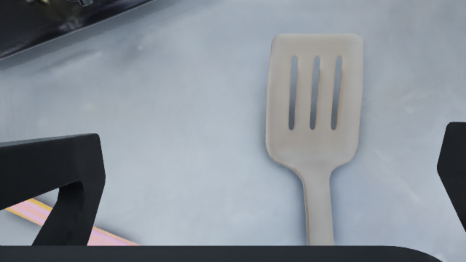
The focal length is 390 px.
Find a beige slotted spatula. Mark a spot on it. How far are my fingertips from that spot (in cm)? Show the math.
Where the fingertips would meet: at (271, 151), depth: about 10.2 cm
Beige slotted spatula: at (287, 146), depth: about 31.8 cm
Ahead = object depth - fingertip depth = 31.8 - 10.2 = 21.6 cm
Right of the fingertips: about 3.5 cm
Down from the fingertips: about 0.7 cm
Distance = sqrt(ahead^2 + right^2 + down^2) = sqrt(21.6^2 + 3.5^2 + 0.7^2) = 21.9 cm
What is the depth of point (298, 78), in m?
0.30
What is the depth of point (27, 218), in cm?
29.9
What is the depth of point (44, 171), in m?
0.07
